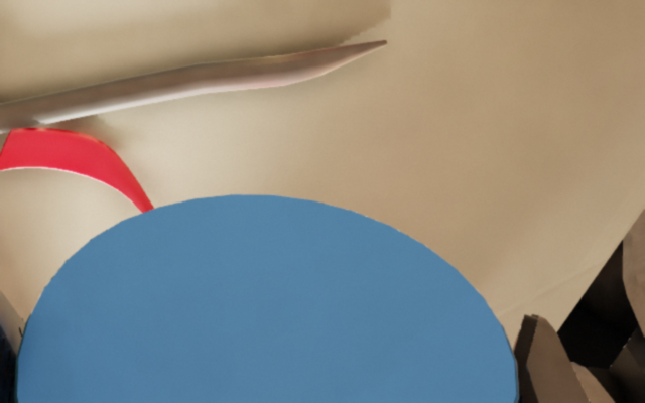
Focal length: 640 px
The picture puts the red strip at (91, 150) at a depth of 7.0 inches.
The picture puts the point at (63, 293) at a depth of 4.4 inches.
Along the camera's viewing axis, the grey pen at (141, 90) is 6.6 inches out.
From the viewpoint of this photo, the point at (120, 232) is 4.7 inches away.
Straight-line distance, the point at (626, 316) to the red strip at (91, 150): 26.7 inches.
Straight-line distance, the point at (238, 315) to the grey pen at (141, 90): 3.3 inches.
